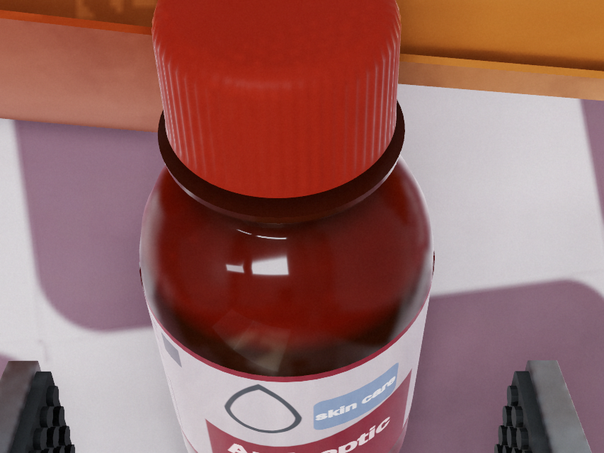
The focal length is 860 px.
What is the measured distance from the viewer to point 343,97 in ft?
0.314

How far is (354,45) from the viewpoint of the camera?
9.5 cm

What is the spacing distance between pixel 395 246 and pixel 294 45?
0.036 m

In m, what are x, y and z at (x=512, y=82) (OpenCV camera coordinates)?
(0.034, -0.023, 0.138)

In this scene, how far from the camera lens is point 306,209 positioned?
10.6 centimetres

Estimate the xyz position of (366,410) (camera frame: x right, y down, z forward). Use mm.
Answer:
(10, 29, 137)

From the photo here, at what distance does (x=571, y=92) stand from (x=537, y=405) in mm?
52

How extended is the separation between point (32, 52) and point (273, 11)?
5.5cm

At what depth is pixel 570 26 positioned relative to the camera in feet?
0.479

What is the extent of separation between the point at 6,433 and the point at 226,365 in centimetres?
3.2

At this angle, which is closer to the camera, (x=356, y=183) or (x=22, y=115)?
(x=356, y=183)

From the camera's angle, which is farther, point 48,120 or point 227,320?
point 48,120

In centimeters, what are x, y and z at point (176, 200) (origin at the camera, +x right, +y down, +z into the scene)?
(-1.8, -0.4, 12.1)

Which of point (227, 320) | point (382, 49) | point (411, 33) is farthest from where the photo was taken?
point (411, 33)

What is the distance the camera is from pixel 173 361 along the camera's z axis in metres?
0.134

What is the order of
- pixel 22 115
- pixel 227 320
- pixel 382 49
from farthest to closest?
1. pixel 22 115
2. pixel 227 320
3. pixel 382 49

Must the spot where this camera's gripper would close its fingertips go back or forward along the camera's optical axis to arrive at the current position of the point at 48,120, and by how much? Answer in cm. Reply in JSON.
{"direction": "forward", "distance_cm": 4.5}

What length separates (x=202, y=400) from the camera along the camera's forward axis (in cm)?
13.6

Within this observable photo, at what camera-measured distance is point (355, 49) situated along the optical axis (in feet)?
0.312

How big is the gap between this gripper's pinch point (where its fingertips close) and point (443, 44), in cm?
6.1

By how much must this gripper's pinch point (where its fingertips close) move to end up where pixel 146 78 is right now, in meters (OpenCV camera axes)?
(-0.024, -0.051, 0.008)

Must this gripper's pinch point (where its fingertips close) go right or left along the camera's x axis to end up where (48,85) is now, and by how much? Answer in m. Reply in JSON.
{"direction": "left", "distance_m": 0.043}

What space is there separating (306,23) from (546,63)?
0.204 ft

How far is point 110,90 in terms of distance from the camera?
0.160 m

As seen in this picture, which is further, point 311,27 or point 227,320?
point 227,320

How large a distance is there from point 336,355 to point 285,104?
42 millimetres

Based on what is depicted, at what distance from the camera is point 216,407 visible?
13.5cm
